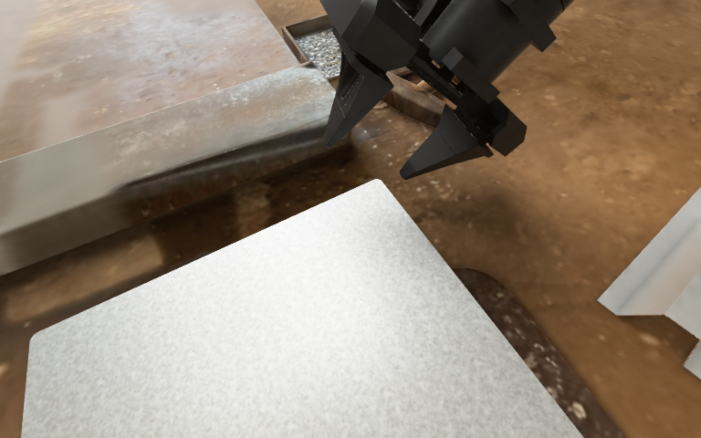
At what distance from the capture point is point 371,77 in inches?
7.08

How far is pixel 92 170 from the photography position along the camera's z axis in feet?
1.041

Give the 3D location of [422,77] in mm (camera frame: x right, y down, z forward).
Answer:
(50, -98, 218)

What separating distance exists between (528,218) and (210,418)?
30.9cm

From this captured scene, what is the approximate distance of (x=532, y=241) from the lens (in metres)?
0.288

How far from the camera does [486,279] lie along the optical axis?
0.261m

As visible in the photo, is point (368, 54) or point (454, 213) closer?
point (368, 54)

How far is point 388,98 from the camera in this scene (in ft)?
1.320

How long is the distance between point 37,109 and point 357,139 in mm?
463

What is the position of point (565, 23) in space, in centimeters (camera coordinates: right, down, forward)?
(33.8, -30.8, 49.6)

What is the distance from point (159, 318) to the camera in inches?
9.70

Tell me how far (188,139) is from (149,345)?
20.5cm

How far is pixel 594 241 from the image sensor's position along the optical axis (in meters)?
0.283

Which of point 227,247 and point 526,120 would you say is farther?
point 526,120

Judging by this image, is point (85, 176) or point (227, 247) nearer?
point (227, 247)

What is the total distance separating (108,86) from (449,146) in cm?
50.6

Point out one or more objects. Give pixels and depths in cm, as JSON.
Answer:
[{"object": "grey rectangular block", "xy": [61, 196], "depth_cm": 30.0}]

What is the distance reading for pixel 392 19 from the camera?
160 mm
